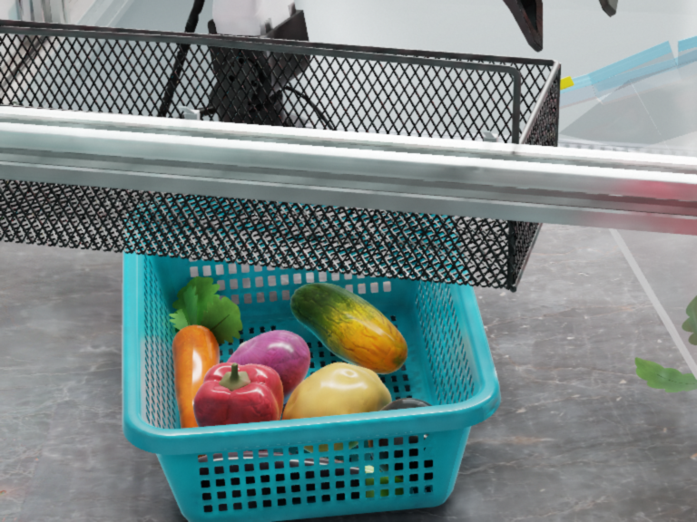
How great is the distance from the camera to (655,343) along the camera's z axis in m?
1.758

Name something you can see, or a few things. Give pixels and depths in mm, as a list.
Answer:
- black wire mesh basket (521,252): 1189 mm
- teal plastic basket (184,472): 1526 mm
- leafy vegetable (665,379): 1585 mm

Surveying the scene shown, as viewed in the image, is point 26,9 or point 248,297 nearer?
point 248,297

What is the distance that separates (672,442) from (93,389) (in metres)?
0.455

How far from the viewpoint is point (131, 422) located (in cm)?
150.2

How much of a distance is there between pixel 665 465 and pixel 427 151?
1.796 feet

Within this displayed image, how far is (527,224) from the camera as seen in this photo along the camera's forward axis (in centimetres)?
120.2

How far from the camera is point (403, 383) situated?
1714mm

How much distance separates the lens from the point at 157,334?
1.694 metres

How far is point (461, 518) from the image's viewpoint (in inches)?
61.71

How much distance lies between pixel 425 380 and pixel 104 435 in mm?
252

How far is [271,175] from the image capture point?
1156mm

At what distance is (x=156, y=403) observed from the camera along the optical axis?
159.4cm

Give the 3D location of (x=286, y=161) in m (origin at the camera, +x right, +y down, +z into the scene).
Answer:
(-0.032, -0.052, 1.140)

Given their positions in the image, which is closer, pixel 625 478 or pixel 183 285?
pixel 625 478

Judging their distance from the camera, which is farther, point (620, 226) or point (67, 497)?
point (67, 497)

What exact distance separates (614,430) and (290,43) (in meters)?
0.495

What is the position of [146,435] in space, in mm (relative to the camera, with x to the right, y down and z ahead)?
(-137, 118, 1489)
